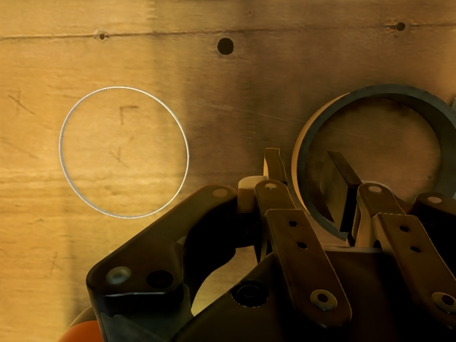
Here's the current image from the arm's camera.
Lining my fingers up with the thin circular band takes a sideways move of 10.8 centimetres to the left.
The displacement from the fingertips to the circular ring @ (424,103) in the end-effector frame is 5.7 centimetres to the right, 3.1 centimetres up and 0.8 centimetres forward.
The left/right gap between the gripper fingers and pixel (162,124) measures 7.4 centimetres to the left.
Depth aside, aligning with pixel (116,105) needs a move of 10.2 centimetres to the left and 2.0 centimetres up.
